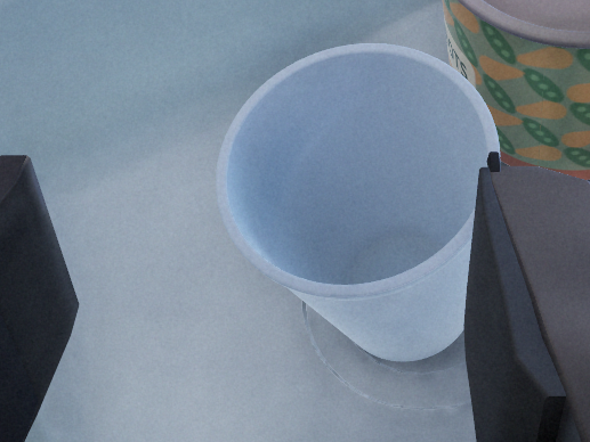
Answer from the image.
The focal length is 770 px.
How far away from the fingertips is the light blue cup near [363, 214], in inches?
approx 3.3 inches
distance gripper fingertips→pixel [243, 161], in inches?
The fingertips are 1.6 inches from pixel [243, 161].
